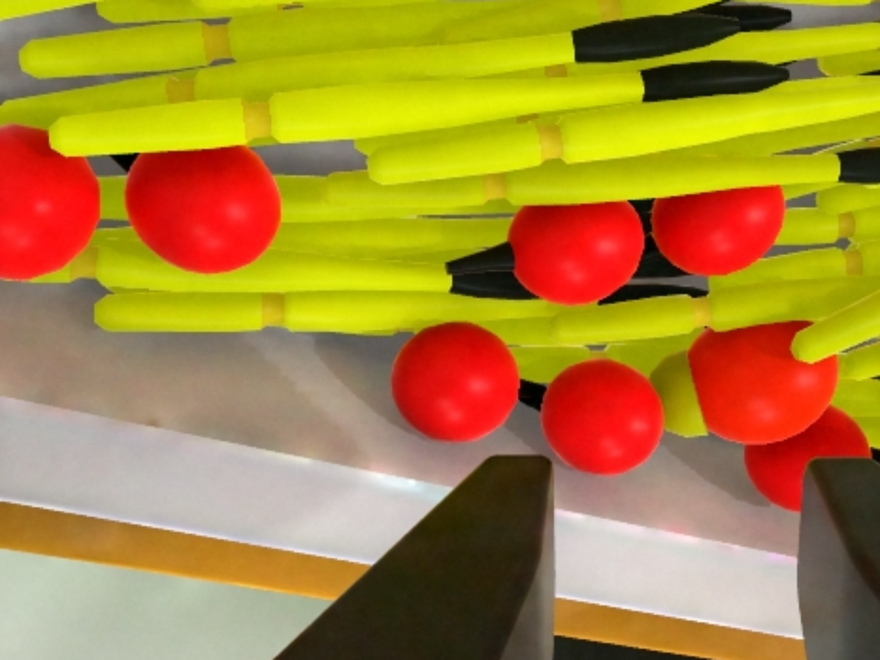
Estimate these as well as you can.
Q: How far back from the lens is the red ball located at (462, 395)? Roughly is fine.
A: About 11 centimeters from the camera.
